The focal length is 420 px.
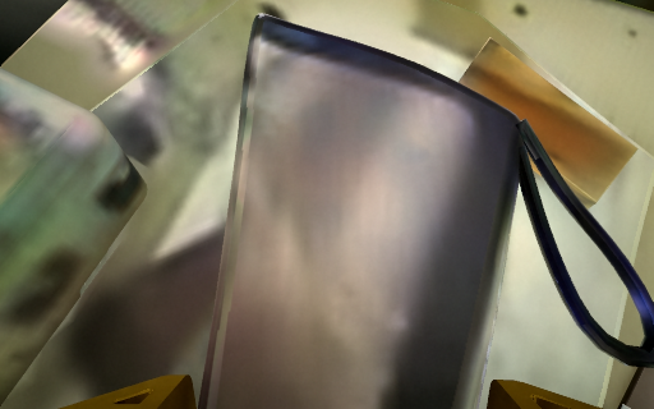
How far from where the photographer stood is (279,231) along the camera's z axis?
0.096 m

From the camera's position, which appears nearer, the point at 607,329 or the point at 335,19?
the point at 607,329

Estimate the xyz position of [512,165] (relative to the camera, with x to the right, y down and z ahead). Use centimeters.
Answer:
(4.7, -1.0, 10.5)

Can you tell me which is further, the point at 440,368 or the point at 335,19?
the point at 335,19

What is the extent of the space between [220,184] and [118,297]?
5.1 centimetres

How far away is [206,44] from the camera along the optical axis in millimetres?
187

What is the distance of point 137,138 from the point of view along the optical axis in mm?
166

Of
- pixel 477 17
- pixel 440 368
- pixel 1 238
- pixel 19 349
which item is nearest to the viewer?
pixel 440 368

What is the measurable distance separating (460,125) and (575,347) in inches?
3.15

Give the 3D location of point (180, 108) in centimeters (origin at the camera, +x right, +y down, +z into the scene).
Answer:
(-6.0, -4.0, 17.2)

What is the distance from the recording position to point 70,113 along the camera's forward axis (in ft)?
0.391

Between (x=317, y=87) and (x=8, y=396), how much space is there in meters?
0.133

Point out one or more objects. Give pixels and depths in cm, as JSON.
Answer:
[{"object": "pouch", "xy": [401, 249], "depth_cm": 9.6}]

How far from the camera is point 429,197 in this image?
0.101 metres

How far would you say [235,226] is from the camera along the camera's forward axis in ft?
0.318

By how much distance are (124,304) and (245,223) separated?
6.9 centimetres

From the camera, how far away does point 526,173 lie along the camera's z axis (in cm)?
10.5

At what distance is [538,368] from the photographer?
5.00 inches
